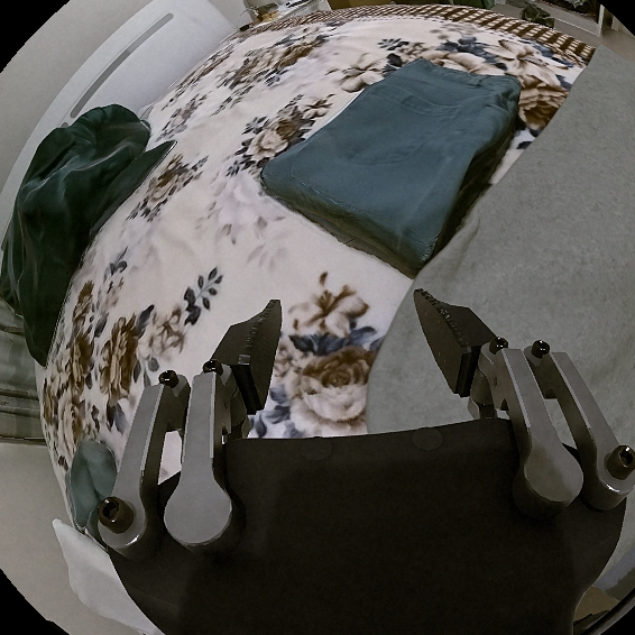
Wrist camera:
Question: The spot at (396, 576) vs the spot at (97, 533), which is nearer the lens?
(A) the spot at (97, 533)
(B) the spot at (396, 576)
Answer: (B) the spot at (396, 576)

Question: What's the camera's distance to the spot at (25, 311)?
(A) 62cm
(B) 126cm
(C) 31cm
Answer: (A) 62cm

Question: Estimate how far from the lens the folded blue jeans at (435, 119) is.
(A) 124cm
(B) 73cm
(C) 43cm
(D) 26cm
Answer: (D) 26cm

